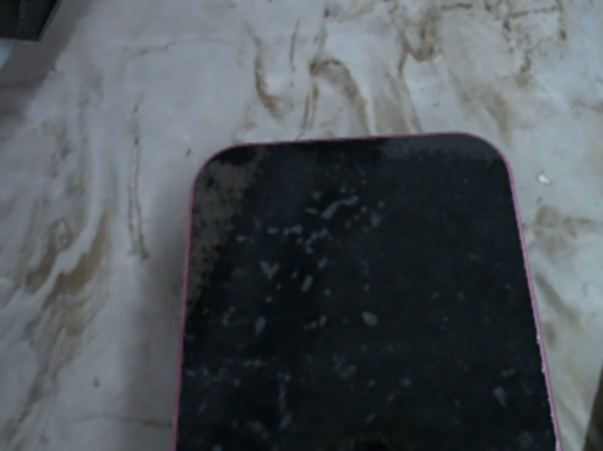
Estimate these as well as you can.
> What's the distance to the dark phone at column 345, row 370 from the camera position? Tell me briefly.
It's 0.099 m away.
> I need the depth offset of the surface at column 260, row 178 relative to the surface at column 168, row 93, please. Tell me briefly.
I'd say -0.065 m.
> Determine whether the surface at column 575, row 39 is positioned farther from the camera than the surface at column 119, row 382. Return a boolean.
True
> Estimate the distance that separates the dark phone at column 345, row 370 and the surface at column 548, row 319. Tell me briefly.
Looks like 0.075 m.
